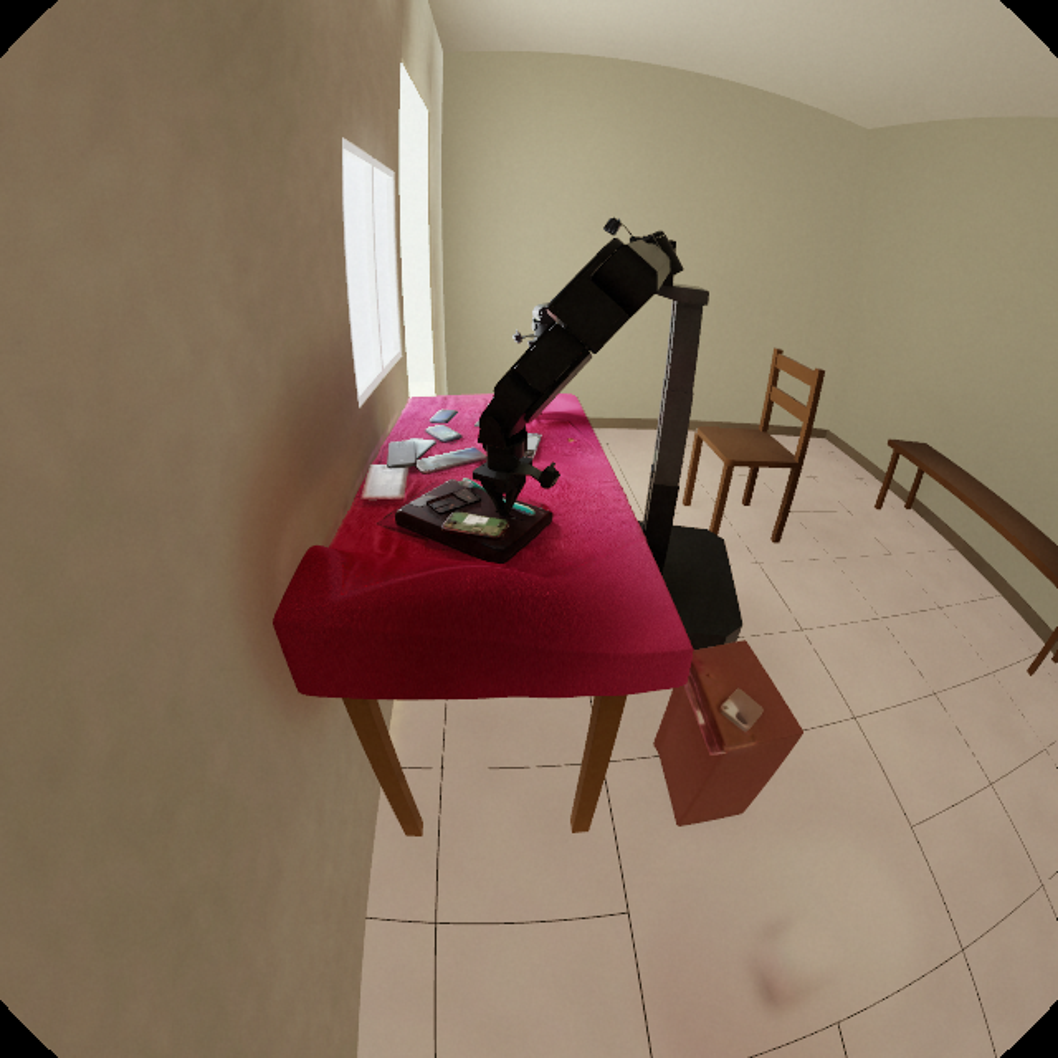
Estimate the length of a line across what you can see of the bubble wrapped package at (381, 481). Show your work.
Actual span ≈ 9.2 cm
Opposite edges: (365, 481), (406, 481)
Span in pixels = 406 - 365 = 41 px
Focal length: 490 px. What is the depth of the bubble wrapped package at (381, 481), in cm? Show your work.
Distance = focal length · actual span / span in pixels = 490 · 9.2 / 41 = 110.0 cm
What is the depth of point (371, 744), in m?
0.803
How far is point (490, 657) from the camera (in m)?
0.626
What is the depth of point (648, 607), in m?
0.729
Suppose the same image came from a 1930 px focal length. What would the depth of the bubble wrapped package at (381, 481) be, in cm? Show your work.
Distance = focal length · actual span / span in pixels = 1930 · 9.2 / 41 = 433.1 cm
